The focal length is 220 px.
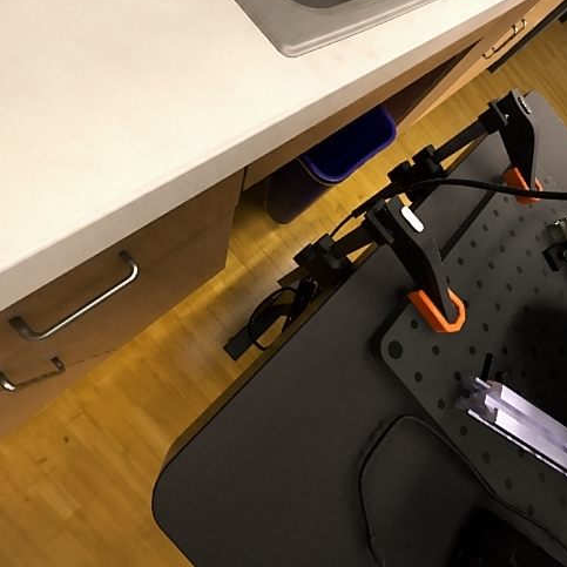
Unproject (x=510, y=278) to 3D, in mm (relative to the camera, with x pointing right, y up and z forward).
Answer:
(205, 7, 202)

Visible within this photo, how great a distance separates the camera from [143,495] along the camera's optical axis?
0.82 m

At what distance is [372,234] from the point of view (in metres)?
0.15

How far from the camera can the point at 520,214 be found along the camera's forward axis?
21.9 centimetres

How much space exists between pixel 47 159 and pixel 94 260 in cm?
10.9

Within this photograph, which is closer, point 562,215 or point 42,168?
point 42,168

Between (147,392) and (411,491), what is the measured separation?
945 mm

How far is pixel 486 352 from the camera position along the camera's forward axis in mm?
183

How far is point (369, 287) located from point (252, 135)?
147 millimetres

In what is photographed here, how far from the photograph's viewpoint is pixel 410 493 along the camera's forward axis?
6.48 inches

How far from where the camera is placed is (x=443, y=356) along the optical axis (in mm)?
171

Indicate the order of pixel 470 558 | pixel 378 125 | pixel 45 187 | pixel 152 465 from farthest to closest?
1. pixel 152 465
2. pixel 378 125
3. pixel 470 558
4. pixel 45 187

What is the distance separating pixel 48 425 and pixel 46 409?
0.173 feet

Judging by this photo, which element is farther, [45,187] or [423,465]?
[423,465]

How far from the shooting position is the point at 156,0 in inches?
5.74

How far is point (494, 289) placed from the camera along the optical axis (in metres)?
0.20

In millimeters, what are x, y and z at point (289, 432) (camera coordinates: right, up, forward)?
(3, -91, 147)

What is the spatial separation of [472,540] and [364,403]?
0.11 metres

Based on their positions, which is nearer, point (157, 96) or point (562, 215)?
point (157, 96)

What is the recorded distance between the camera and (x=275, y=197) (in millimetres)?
881

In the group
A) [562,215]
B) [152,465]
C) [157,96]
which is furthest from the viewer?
[152,465]

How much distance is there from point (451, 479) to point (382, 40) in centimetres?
39.7

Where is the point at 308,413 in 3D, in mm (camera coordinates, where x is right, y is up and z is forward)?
(16, -82, 151)
